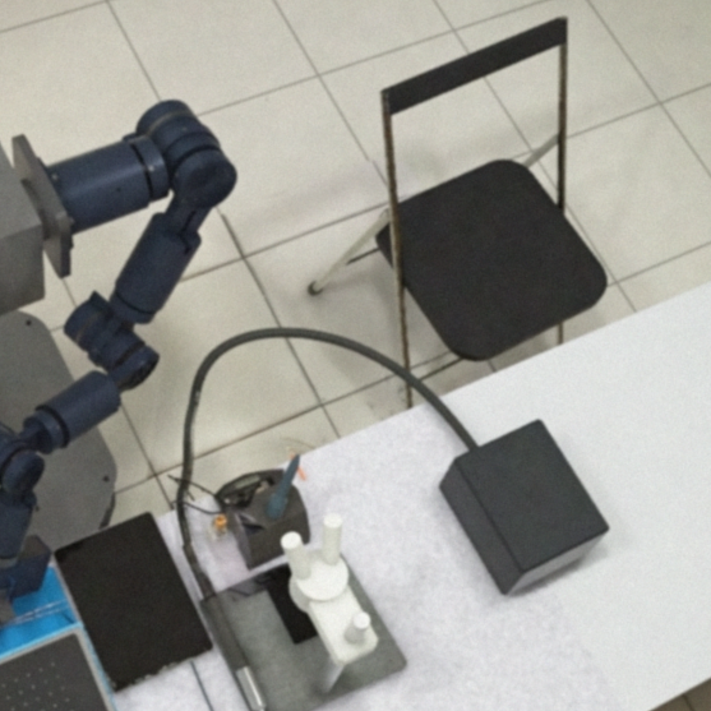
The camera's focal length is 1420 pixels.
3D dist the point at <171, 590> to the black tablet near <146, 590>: 0.04 m.
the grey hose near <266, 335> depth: 2.36 m.
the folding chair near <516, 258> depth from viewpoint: 2.98 m.
